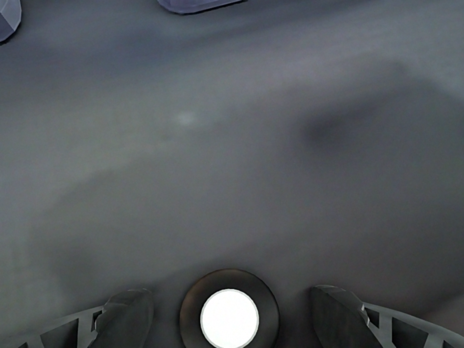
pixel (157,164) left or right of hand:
left
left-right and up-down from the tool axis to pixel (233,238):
0.0 centimeters right and 1.8 centimeters up
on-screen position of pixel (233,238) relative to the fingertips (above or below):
above
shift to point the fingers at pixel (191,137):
1.4 centimeters left and 4.6 centimeters up
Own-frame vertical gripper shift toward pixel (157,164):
up
